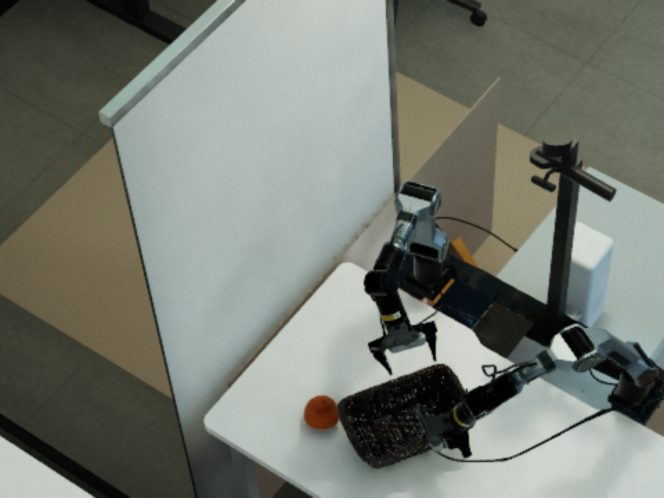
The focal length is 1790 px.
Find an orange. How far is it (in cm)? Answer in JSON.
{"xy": [314, 408], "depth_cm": 429.7}
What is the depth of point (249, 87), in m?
3.92
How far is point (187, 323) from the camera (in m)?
4.17
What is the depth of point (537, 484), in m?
4.24
